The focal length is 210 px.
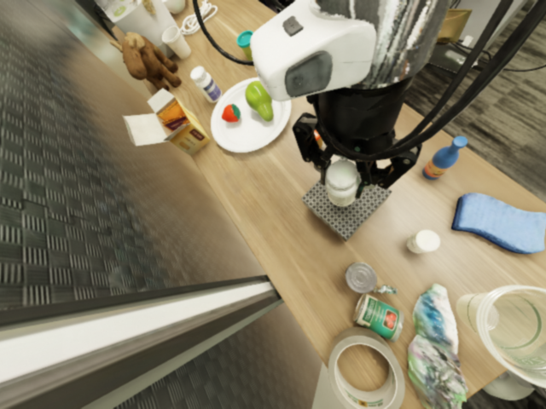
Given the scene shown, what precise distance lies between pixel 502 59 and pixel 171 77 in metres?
0.771

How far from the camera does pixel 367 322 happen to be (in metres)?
0.321

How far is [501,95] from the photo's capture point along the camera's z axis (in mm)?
1323

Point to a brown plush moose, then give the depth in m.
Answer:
[136,55], 0.531 m

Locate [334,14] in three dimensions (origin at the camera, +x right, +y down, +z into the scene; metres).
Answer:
(0.036, -0.107, 0.119)

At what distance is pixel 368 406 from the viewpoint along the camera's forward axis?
301 millimetres

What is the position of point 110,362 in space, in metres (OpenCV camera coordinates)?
(-0.105, 0.103, 0.144)

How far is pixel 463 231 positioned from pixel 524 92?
177.4cm

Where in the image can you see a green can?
[371, 314]

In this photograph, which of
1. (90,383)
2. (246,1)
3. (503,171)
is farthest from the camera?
(503,171)

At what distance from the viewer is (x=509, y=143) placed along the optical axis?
4.066 feet

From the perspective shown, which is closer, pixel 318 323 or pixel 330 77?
pixel 330 77

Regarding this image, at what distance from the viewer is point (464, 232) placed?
0.347 meters

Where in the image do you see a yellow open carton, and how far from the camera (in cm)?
(153, 124), 53.5 cm

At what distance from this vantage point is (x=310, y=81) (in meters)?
0.136

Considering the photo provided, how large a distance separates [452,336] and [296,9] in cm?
44.6

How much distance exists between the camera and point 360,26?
11.3cm

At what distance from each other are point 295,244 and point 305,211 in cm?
7.3

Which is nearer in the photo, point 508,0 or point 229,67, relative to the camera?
point 508,0

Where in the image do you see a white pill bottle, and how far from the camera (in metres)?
[346, 197], 0.287 metres

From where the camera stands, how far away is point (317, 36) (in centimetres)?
12.1
